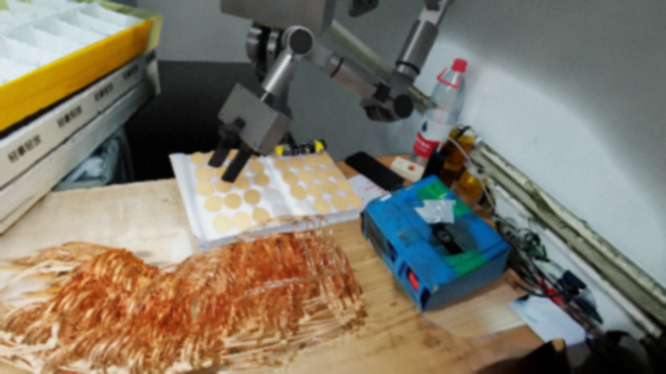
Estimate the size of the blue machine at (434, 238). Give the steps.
Actual size ≈ 25.3 cm
Edge pixels: (397, 189), (473, 290)
Size in the image = √((473 - 397)² + (290 - 189)²) = 126 px
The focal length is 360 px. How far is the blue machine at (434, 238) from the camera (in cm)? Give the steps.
Distance = focal length · actual size / size in the image = 360 · 25.3 / 126 = 72.3 cm
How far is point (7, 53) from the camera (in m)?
0.76
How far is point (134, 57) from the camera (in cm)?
93.8
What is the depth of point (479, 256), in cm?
67.3
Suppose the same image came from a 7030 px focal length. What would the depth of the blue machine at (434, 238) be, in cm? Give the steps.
Distance = focal length · actual size / size in the image = 7030 · 25.3 / 126 = 1411.6 cm
